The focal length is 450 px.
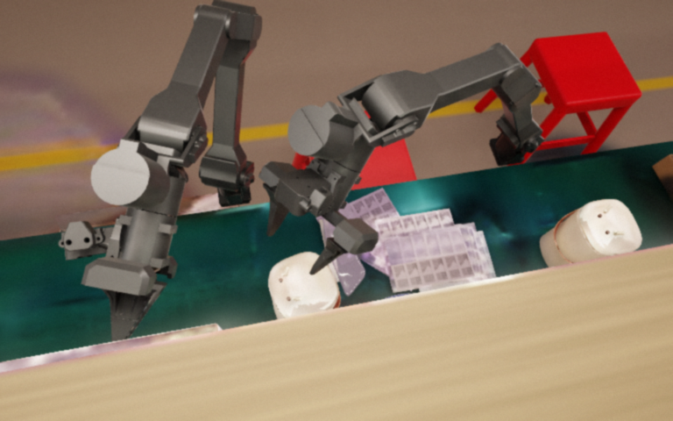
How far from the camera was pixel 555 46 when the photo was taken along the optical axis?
1.60 metres

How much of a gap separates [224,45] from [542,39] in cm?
138.7

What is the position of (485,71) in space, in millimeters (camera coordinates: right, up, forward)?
(195, 181, 586)

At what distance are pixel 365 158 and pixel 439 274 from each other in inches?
16.17

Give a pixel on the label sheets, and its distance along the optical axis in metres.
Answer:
(434, 249), 0.919 metres

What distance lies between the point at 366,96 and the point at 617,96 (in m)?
1.37

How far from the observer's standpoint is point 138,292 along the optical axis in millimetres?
449

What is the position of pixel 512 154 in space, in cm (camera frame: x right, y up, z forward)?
(38.6, 12.2, 98.6)

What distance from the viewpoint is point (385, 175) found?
4.349 feet

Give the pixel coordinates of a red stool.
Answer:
(573, 64)

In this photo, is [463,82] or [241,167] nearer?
[463,82]

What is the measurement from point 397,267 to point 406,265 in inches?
0.75

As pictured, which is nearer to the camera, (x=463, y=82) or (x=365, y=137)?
(x=365, y=137)

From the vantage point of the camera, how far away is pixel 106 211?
1192mm

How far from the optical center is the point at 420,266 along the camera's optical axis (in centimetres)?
90.2

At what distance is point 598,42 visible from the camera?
162.7cm

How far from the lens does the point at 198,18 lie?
597mm

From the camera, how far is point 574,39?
162.3 centimetres

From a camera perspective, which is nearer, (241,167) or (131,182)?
(131,182)
